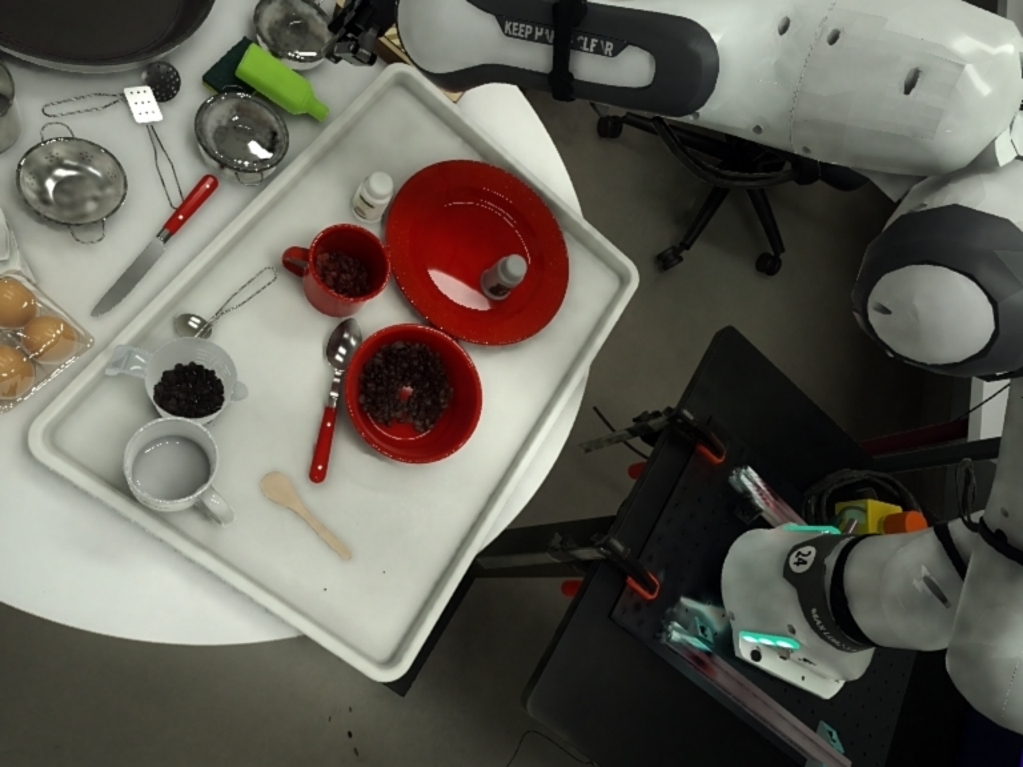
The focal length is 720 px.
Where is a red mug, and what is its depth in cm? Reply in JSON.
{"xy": [380, 270], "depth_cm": 83.2}
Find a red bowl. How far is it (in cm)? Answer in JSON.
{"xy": [452, 436], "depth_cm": 85.0}
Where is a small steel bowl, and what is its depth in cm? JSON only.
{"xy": [72, 171], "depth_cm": 77.0}
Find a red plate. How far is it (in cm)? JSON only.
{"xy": [500, 217], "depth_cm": 99.0}
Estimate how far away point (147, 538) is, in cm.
72.7
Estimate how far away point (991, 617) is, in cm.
54.0
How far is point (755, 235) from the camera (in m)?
2.264
